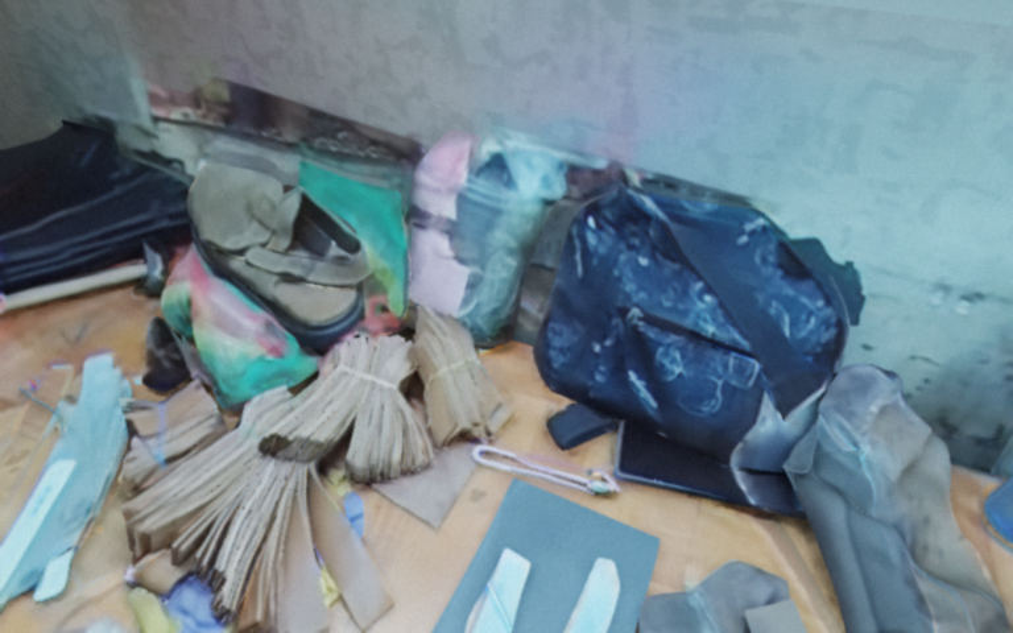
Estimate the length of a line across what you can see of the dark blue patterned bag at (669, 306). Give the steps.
True span ≈ 27.4 cm
Edges: (560, 260), (834, 377)
Span in the image = √((834 - 560)² + (377 - 260)²) = 298 px
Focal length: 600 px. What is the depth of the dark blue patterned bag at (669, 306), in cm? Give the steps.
Distance = focal length × true span / span in the image = 600 × 27.4 / 298 = 55.2 cm
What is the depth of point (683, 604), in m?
0.47
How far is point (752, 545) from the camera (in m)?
0.52
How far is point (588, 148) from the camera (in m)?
0.66
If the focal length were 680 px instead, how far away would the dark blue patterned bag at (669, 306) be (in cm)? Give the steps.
Distance = focal length × true span / span in the image = 680 × 27.4 / 298 = 62.5 cm
